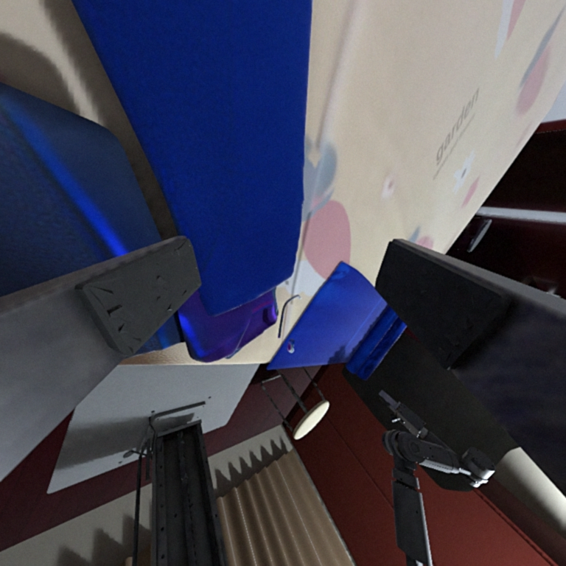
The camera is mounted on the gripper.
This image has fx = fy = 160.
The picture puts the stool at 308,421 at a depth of 1060 millimetres.
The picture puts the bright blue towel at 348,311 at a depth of 463 millimetres.
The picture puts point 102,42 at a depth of 87 millimetres.
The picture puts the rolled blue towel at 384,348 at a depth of 630 millimetres.
